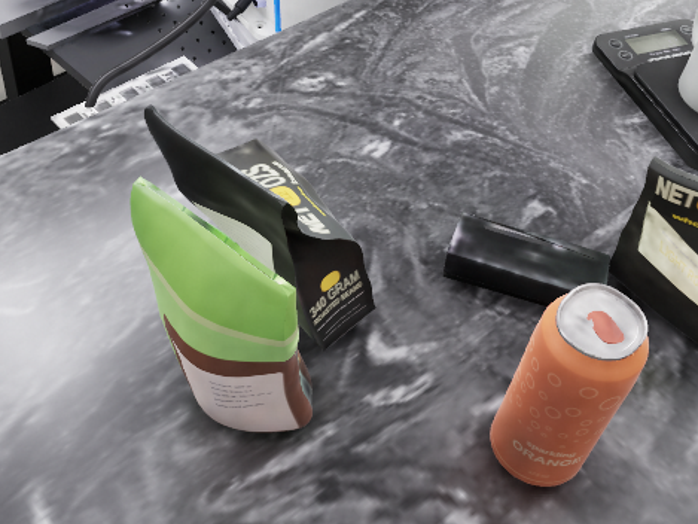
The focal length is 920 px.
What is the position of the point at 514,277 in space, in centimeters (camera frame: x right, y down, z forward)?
(12.9, 1.2, 72.1)

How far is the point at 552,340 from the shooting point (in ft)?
1.75

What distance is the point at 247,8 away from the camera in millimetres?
1203

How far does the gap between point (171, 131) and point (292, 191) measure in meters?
0.10

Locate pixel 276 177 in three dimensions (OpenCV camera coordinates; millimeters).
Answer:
(-49, -57, 622)

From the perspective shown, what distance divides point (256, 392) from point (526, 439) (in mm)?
176

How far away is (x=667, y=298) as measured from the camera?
71.4 cm

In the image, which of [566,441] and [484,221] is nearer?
[566,441]

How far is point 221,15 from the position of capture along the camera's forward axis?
1253 mm

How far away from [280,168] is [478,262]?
0.18 meters

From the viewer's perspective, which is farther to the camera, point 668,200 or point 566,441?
point 668,200

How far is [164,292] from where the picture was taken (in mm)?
537

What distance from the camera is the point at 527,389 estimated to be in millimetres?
571

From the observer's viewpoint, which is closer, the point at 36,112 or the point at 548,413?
the point at 548,413

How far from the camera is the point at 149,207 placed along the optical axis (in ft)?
1.68

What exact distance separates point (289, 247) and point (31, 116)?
56.78 inches

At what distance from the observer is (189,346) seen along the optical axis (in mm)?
542
